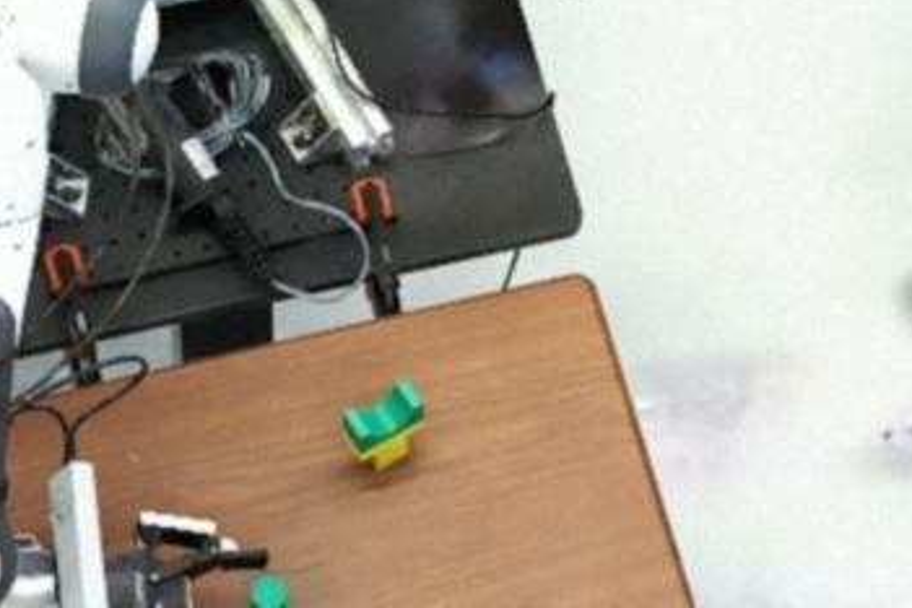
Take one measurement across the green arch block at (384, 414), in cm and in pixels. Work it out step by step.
Real size ≈ 6.5 cm
Opposite edges: (348, 435), (417, 396)
Apparent size = sqrt((417 - 348)^2 + (435 - 396)^2) = 79 px
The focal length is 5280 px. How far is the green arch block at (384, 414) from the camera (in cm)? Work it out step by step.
Depth = focal length * real size / apparent size = 5280 * 6.5 / 79 = 434.4 cm
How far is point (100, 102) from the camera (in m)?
4.556
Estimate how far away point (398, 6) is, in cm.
463.7
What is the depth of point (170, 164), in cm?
409.7
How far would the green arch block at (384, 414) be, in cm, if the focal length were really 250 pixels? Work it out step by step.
Depth = focal length * real size / apparent size = 250 * 6.5 / 79 = 20.6 cm
